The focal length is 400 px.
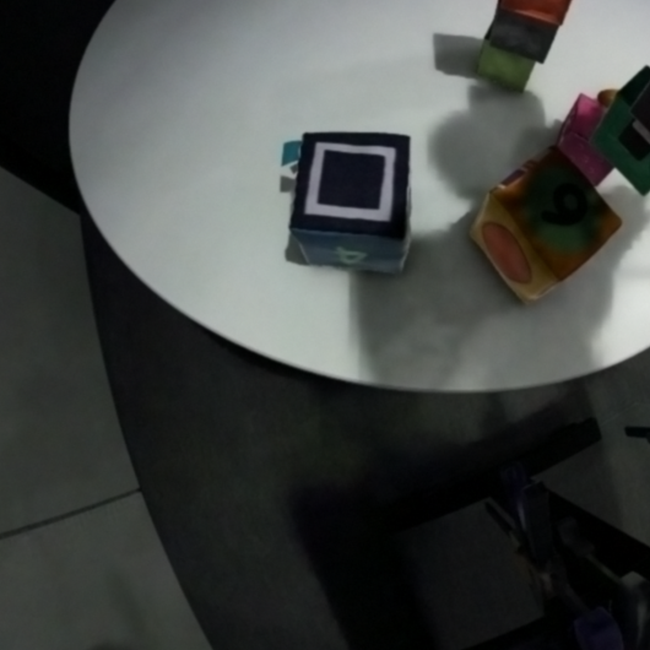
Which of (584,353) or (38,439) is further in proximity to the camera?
(38,439)

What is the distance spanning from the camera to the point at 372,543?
96.5cm

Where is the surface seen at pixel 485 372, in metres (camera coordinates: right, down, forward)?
(0.126, 0.038, 0.299)

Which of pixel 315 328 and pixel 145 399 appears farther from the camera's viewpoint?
pixel 145 399

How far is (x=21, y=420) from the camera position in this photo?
724mm

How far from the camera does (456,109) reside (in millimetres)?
337

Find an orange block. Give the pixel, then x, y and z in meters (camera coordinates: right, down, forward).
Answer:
[562, 206], at (0.161, -0.079, 0.232)

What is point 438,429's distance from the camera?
987 millimetres

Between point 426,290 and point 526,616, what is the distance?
3.793ft

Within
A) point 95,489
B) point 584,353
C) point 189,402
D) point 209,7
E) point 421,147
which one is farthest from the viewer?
point 189,402

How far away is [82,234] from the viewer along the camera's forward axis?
1.235m

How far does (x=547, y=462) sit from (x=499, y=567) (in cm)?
34.9

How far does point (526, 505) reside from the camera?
0.239 meters

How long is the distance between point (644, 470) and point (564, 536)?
101.1 centimetres

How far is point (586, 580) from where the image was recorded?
0.736 ft

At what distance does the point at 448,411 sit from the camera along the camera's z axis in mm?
991

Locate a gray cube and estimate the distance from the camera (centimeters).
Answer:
(537, 39), 25.2 centimeters

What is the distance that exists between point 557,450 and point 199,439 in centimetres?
94.5

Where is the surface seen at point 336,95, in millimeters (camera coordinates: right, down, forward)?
(12, -229, 356)
